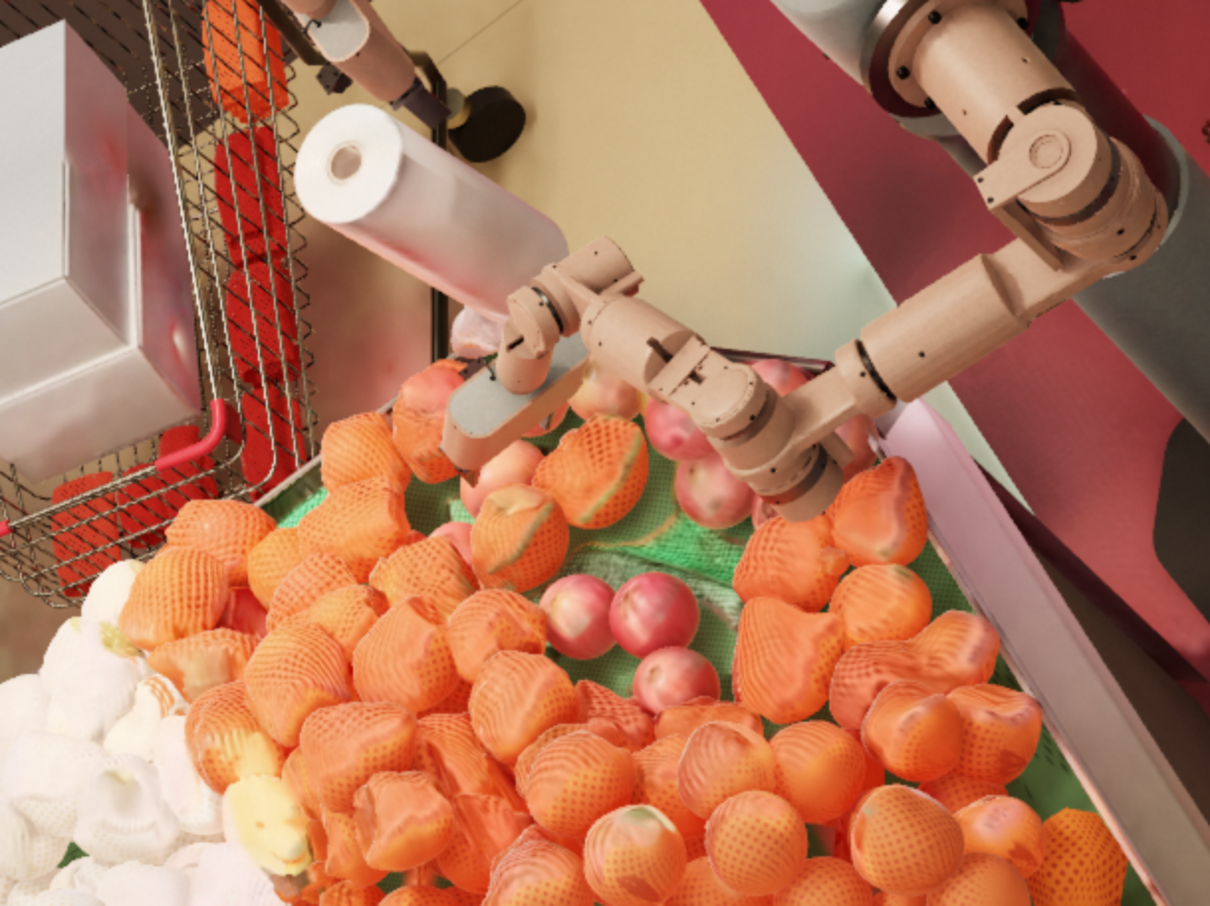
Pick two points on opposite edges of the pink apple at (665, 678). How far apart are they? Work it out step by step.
Real size ≈ 7.4 cm
Endpoints: (632, 686), (713, 668)
Size in the image = √((713 − 632)² + (686 − 668)²) = 83 px
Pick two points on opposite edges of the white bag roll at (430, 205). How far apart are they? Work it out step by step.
Real size ≈ 11.2 cm
Endpoints: (394, 263), (460, 160)
Size in the image = √((460 − 394)² + (263 − 160)²) = 122 px
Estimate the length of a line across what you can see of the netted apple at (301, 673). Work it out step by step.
Real size ≈ 10.0 cm
Endpoints: (252, 713), (339, 645)
Size in the image = √((339 − 252)² + (713 − 645)²) = 110 px
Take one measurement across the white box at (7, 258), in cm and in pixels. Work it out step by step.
Real size ≈ 39.4 cm
Endpoints: (7, 45), (7, 396)
Size in the image = 396 − 45 = 351 px
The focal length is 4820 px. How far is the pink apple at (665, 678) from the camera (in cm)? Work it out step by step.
Distance from the camera = focal length × real size ÷ size in the image = 4820 × 7.4 ÷ 83 = 429.7 cm
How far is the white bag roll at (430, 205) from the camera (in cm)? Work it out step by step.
Distance from the camera = focal length × real size ÷ size in the image = 4820 × 11.2 ÷ 122 = 442.5 cm
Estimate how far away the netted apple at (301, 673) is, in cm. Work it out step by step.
Distance from the camera = focal length × real size ÷ size in the image = 4820 × 10.0 ÷ 110 = 438.2 cm
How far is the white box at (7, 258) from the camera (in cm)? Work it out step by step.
Distance from the camera = focal length × real size ÷ size in the image = 4820 × 39.4 ÷ 351 = 541.0 cm
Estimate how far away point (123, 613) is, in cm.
455.6
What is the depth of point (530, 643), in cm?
434.7
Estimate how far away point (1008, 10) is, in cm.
399.1
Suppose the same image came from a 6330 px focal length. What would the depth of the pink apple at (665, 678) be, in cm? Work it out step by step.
Distance from the camera = focal length × real size ÷ size in the image = 6330 × 7.4 ÷ 83 = 564.4 cm
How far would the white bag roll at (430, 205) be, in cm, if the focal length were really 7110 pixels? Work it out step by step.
Distance from the camera = focal length × real size ÷ size in the image = 7110 × 11.2 ÷ 122 = 652.7 cm
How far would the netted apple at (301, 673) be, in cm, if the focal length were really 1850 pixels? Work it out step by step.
Distance from the camera = focal length × real size ÷ size in the image = 1850 × 10.0 ÷ 110 = 168.2 cm
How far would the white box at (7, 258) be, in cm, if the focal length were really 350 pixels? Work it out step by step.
Distance from the camera = focal length × real size ÷ size in the image = 350 × 39.4 ÷ 351 = 39.3 cm
